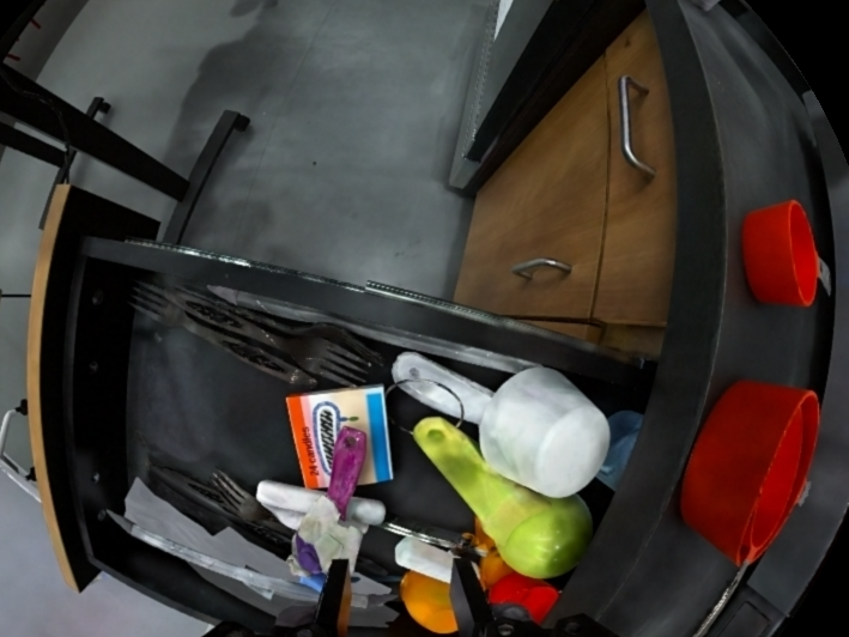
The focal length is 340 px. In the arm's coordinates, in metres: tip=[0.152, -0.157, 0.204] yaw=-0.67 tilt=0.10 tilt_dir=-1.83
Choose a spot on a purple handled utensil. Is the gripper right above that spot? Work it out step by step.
Purple handled utensil: pixel (315, 532)
Spot straight below the gripper: (388, 456)
Error right in the image: about -0.051 m
Error up in the image: about -0.051 m
Image right, in the arm's axes = (cos(yaw), sin(yaw)) = (cos(-0.67), sin(-0.67)) = (0.784, -0.621)
Image up, in the arm's axes = (-sin(yaw), cos(yaw)) = (0.621, 0.784)
Move = error right * image right + error up * image up = -0.051 * (0.784, -0.621) + (-0.051) * (0.621, 0.784) = (-0.072, -0.008) m
Goal = tip + move = (0.152, -0.157) + (-0.072, -0.008) = (0.080, -0.165) m
Distance to move = sqrt((-0.072)^2 + (-0.008)^2) = 0.072 m
Lined up (within 0.02 m)? 0.072 >= 0.02, so no
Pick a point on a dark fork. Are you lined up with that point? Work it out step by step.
Dark fork: pixel (289, 372)
Spot straight below the gripper: (388, 456)
Error right in the image: about -0.069 m
Error up in the image: about 0.058 m
Image right, in the arm's axes = (cos(yaw), sin(yaw)) = (cos(-0.67), sin(-0.67)) = (0.784, -0.621)
Image up, in the arm's axes = (-sin(yaw), cos(yaw)) = (0.621, 0.784)
Move = error right * image right + error up * image up = -0.069 * (0.784, -0.621) + 0.058 * (0.621, 0.784) = (-0.018, 0.088) m
Goal = tip + move = (0.152, -0.157) + (-0.018, 0.088) = (0.134, -0.069) m
Distance to move = sqrt((-0.018)^2 + 0.088^2) = 0.090 m
Lined up (within 0.02 m)? 0.090 >= 0.02, so no
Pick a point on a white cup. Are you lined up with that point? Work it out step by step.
White cup: pixel (557, 422)
Spot straight below the gripper: (388, 456)
Error right in the image: about 0.093 m
Error up in the image: about 0.040 m
Image right, in the arm's axes = (cos(yaw), sin(yaw)) = (cos(-0.67), sin(-0.67)) = (0.784, -0.621)
Image up, in the arm's axes = (-sin(yaw), cos(yaw)) = (0.621, 0.784)
Move = error right * image right + error up * image up = 0.093 * (0.784, -0.621) + 0.040 * (0.621, 0.784) = (0.098, -0.026) m
Goal = tip + move = (0.152, -0.157) + (0.098, -0.026) = (0.250, -0.183) m
Distance to move = sqrt(0.098^2 + (-0.026)^2) = 0.101 m
Lined up (within 0.02 m)? 0.101 >= 0.02, so no
